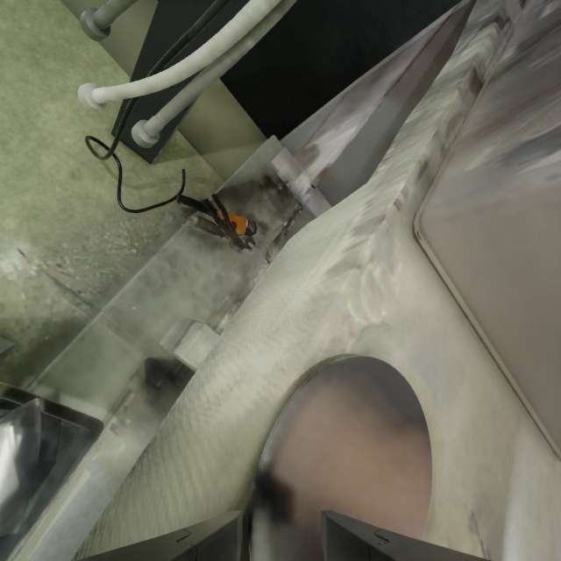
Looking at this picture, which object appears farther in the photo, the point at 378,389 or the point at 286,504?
the point at 378,389

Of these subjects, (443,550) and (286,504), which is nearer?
(443,550)

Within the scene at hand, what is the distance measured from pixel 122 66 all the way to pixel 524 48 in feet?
3.894

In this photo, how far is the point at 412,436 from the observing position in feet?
0.558

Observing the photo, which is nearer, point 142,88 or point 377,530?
point 377,530

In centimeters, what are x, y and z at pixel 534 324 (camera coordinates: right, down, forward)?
(16.3, 2.8, 21.2)

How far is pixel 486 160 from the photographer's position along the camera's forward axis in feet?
0.651

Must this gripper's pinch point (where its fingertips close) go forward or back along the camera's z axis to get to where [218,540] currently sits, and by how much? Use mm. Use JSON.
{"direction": "back", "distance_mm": 32}

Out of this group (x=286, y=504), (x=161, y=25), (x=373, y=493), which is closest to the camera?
(x=286, y=504)

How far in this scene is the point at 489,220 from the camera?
0.579 feet

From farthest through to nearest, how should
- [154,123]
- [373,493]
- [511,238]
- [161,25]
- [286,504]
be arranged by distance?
[161,25], [154,123], [511,238], [373,493], [286,504]

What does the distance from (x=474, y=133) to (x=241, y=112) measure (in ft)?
4.195

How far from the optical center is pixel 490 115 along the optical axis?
24.4 cm

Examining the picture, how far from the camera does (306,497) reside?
12.7cm

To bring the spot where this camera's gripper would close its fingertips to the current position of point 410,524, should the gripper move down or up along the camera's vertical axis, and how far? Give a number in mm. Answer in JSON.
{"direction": "down", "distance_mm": 32}

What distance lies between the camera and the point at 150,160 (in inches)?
42.45

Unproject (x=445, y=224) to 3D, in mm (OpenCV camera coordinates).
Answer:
(98, -33, 196)

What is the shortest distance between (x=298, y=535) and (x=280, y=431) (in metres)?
0.039

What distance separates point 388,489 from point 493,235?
0.143m

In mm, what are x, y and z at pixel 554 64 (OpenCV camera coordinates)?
(189, -149, 228)

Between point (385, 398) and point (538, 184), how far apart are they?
12.3cm

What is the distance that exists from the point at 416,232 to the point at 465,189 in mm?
39

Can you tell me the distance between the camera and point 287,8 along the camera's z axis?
7.85 inches

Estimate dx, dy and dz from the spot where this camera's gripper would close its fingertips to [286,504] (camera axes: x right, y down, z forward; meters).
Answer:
(0.002, -0.005, 0.003)

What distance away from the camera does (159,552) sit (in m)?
0.067

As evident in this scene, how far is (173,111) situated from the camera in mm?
282

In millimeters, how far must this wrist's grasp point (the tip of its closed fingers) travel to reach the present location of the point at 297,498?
10
